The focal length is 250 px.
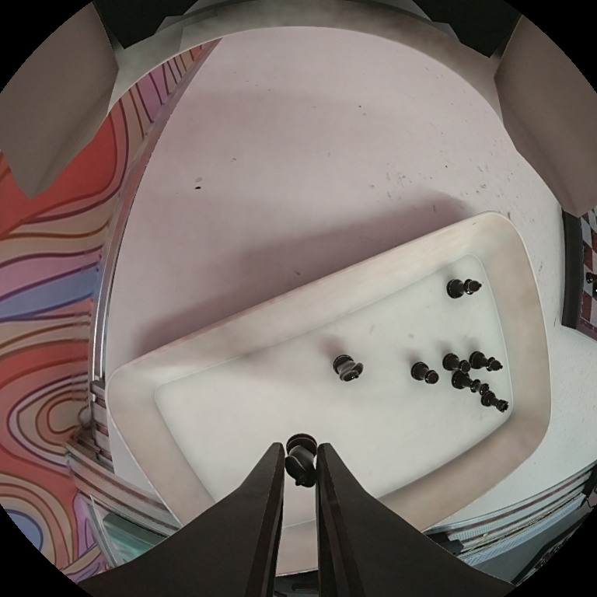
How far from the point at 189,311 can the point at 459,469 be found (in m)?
0.229

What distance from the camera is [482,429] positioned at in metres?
0.141

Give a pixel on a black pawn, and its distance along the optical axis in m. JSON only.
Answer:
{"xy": [423, 372], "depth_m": 0.133}

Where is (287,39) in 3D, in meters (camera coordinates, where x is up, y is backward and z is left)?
(0.270, -0.159, 0.012)

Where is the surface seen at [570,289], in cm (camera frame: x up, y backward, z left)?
(0.9, -13.8, -26.6)

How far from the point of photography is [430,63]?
0.158 m

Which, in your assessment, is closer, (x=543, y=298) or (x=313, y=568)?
(x=313, y=568)

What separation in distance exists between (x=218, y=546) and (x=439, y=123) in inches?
10.52

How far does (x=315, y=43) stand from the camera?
15.9 cm

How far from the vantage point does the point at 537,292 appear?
0.107 metres

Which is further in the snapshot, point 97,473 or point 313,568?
point 97,473

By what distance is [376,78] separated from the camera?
156mm

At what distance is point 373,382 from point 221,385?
0.094 metres

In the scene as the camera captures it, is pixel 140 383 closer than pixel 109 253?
Yes

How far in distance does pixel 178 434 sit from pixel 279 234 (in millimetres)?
152

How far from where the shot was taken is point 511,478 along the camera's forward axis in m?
0.141

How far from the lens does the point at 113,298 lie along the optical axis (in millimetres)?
148

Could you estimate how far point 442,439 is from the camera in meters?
0.141
